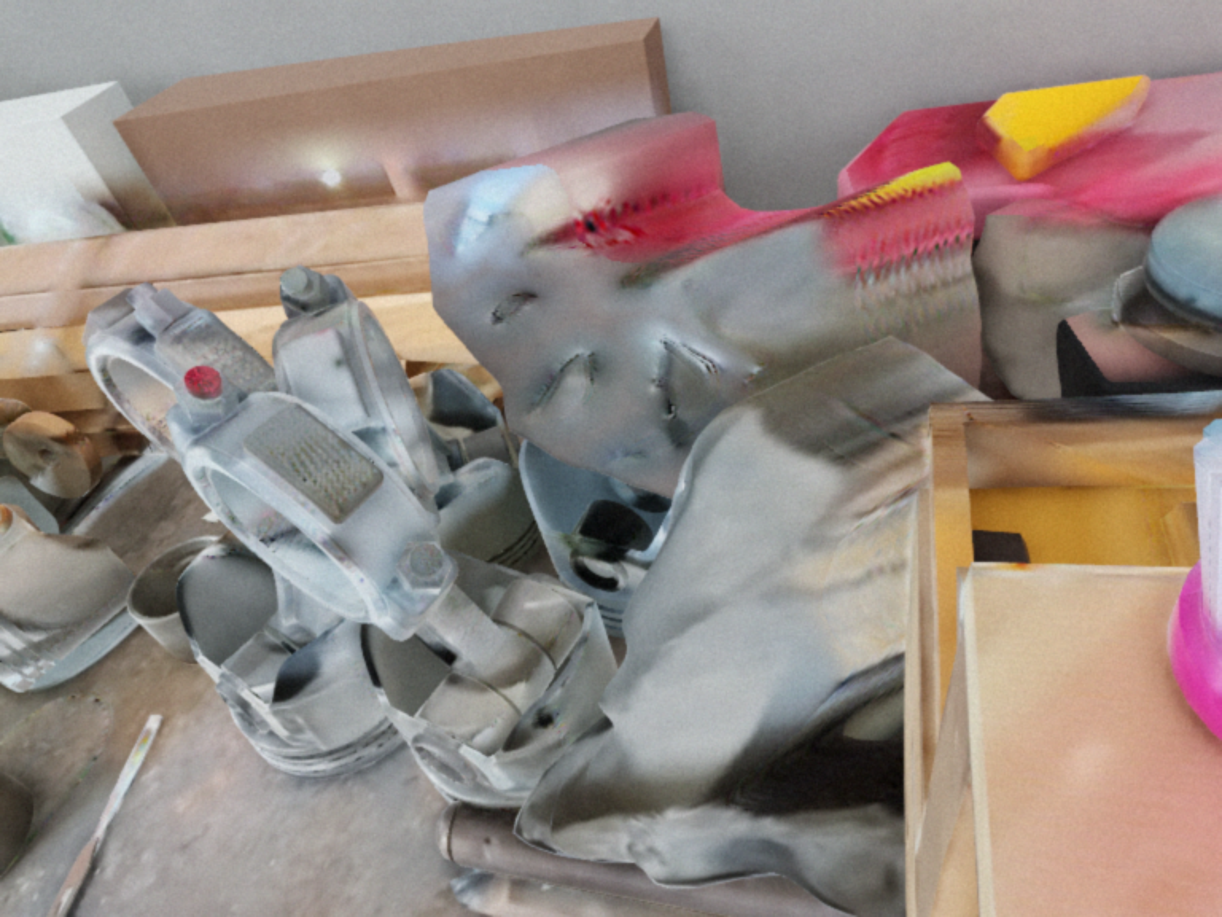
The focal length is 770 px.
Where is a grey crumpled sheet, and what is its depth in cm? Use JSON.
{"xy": [813, 502], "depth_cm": 24.8}
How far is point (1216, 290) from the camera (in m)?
0.333
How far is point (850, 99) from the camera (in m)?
0.558
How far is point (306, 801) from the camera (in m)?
0.357
